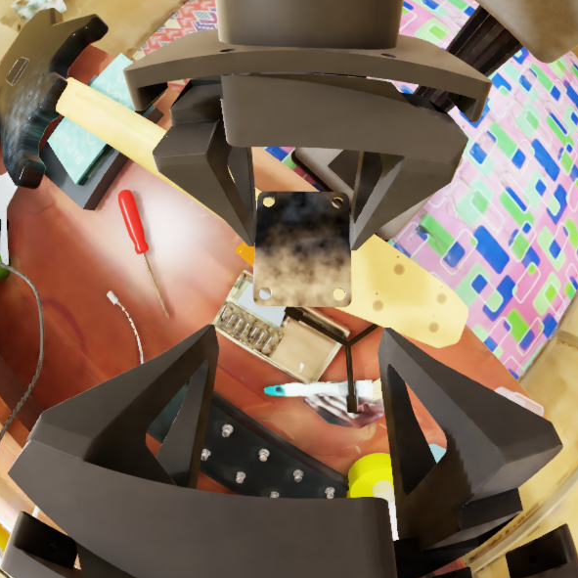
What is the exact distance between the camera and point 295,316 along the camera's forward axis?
364 millimetres

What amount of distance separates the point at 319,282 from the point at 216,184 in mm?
78

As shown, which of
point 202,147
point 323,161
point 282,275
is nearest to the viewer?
point 202,147

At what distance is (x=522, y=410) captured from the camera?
48 mm

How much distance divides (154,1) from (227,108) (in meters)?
1.688

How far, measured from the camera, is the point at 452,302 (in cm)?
23.1

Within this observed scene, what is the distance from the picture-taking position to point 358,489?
0.374 meters

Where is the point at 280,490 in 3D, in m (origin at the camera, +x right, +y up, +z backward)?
(-0.014, -0.302, -0.382)

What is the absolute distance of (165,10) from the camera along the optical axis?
972mm

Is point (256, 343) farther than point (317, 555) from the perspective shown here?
Yes

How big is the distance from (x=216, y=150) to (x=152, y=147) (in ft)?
0.770

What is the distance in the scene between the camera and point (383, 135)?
72 mm

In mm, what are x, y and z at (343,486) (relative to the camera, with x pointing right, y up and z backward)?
(83, -303, -387)

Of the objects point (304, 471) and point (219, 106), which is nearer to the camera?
point (219, 106)

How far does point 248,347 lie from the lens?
381 mm

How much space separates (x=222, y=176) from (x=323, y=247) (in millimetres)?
75

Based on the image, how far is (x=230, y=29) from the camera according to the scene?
0.059 meters
